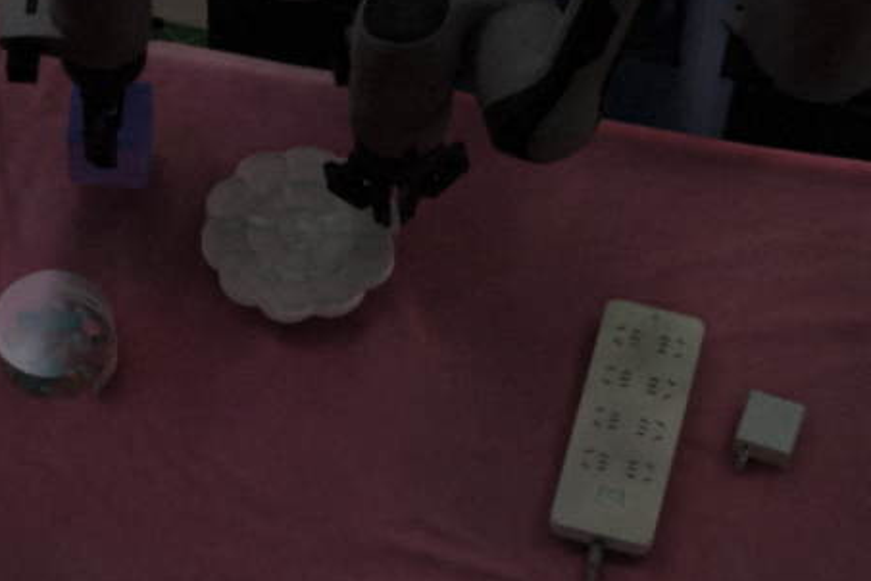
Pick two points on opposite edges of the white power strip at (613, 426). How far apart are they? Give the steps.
Real size ~ 8.9 cm
Edge pixels: (577, 417), (676, 442)
Size in pixels = sqrt((676 - 577)**2 + (442 - 417)**2) = 102 px
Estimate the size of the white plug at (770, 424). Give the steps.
Real size ~ 5.6 cm
Edge pixels: (758, 459), (779, 398)
Size in pixels = sqrt((779 - 758)**2 + (459 - 398)**2) = 65 px
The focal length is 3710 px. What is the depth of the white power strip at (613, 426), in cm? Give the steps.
Distance from the camera = focal length * real size / size in pixels = 3710 * 8.9 / 102 = 323.7 cm
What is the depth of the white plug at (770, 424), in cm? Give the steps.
Distance from the camera = focal length * real size / size in pixels = 3710 * 5.6 / 65 = 319.6 cm
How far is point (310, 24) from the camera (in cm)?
349.5
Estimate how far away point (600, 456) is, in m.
3.213
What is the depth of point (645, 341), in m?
3.266
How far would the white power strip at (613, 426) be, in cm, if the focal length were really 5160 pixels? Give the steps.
Distance from the camera = focal length * real size / size in pixels = 5160 * 8.9 / 102 = 450.2 cm
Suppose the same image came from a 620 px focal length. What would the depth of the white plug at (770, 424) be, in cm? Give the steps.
Distance from the camera = focal length * real size / size in pixels = 620 * 5.6 / 65 = 53.4 cm
